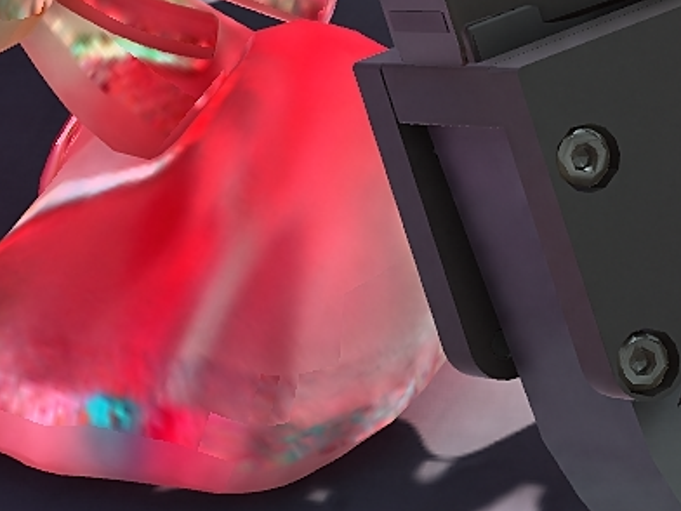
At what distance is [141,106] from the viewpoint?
28.19 inches

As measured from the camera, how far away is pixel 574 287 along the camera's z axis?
0.577 m

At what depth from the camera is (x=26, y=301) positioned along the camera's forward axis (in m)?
0.715

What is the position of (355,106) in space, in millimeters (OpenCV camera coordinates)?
(2, -16, 718)

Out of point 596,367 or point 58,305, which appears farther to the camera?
point 58,305

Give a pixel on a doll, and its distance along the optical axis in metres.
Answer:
(198, 338), 0.706 metres

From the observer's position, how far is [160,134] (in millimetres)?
716

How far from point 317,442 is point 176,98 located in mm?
41

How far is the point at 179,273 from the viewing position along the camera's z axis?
71.0 centimetres

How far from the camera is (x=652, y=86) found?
22.70 inches

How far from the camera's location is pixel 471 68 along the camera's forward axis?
582 millimetres

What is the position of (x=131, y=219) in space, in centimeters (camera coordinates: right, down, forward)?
(-2.3, -0.4, 71.5)

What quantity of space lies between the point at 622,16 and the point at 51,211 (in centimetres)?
15.0

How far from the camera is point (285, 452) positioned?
0.707m

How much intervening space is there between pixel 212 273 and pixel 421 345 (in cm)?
2.4

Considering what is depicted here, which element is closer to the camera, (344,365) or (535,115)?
(535,115)
